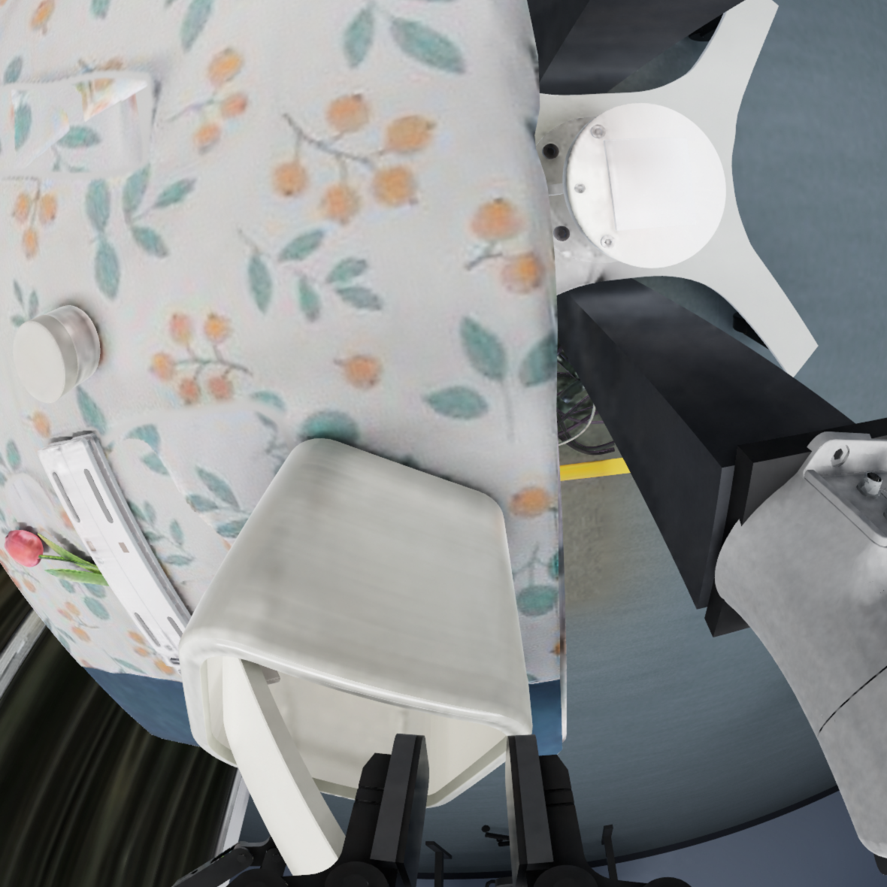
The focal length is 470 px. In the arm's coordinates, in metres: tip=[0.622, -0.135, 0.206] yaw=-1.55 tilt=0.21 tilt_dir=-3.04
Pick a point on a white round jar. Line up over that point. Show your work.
White round jar: at (88, 335)
Going straight down, the gripper lands at: (468, 427)
Offset right in the image ≈ -0.230 m
Offset up in the image ≈ 0.073 m
Image right, in the arm's axes = (cos(yaw), sin(yaw)) = (cos(-1.55), sin(-1.55)) = (0.021, -1.000)
Image up, in the arm's axes = (-sin(yaw), cos(yaw)) = (1.000, 0.021)
Move = offset right · image right + offset up · image up = -0.230 · (0.021, -1.000) + 0.073 · (1.000, 0.021) = (0.068, 0.232) m
Target = tip + move = (0.622, -0.135) + (0.068, 0.232) = (0.690, 0.097) m
Length of the move = √(0.068² + 0.232²) = 0.242 m
Lined up before the move (within 0.02 m)? 0.242 ≥ 0.02, so no
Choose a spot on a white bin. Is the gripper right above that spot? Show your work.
White bin: at (370, 549)
Going straight down, the gripper lands at: (468, 427)
Offset right in the image ≈ -0.042 m
Offset up in the image ≈ -0.017 m
Image right, in the arm's axes = (cos(yaw), sin(yaw)) = (cos(-1.55), sin(-1.55)) = (0.021, -1.000)
Image up, in the arm's axes = (-sin(yaw), cos(yaw)) = (1.000, 0.021)
Move = offset right · image right + offset up · image up = -0.042 · (0.021, -1.000) + (-0.017) · (1.000, 0.021) = (-0.018, 0.042) m
Target = tip + move = (0.622, -0.135) + (-0.018, 0.042) = (0.604, -0.093) m
Length of the move = √((-0.018)² + 0.042²) = 0.046 m
Lined up (within 0.02 m)? 0.046 ≥ 0.02, so no
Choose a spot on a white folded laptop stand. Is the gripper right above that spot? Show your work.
White folded laptop stand: at (82, 495)
Going straight down, the gripper lands at: (468, 427)
Offset right in the image ≈ -0.286 m
Offset up in the image ≈ -0.040 m
Image right, in the arm's axes = (cos(yaw), sin(yaw)) = (cos(-1.55), sin(-1.55)) = (0.021, -1.000)
Image up, in the arm's axes = (-sin(yaw), cos(yaw)) = (1.000, 0.021)
Move = offset right · image right + offset up · image up = -0.286 · (0.021, -1.000) + (-0.040) · (1.000, 0.021) = (-0.046, 0.285) m
Target = tip + move = (0.622, -0.135) + (-0.046, 0.285) = (0.576, 0.150) m
Length of the move = √((-0.046)² + 0.285²) = 0.289 m
Lined up (within 0.02 m)? 0.289 ≥ 0.02, so no
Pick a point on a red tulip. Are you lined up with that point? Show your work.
Red tulip: at (31, 552)
Going straight down, the gripper lands at: (468, 427)
Offset right in the image ≈ -0.405 m
Offset up in the image ≈ -0.106 m
Image right, in the arm's axes = (cos(yaw), sin(yaw)) = (cos(-1.55), sin(-1.55)) = (0.021, -1.000)
Image up, in the arm's axes = (-sin(yaw), cos(yaw)) = (1.000, 0.021)
Move = offset right · image right + offset up · image up = -0.405 · (0.021, -1.000) + (-0.106) · (1.000, 0.021) = (-0.115, 0.403) m
Target = tip + move = (0.622, -0.135) + (-0.115, 0.403) = (0.507, 0.268) m
Length of the move = √((-0.115)² + 0.403²) = 0.419 m
Lined up (within 0.02 m)? 0.419 ≥ 0.02, so no
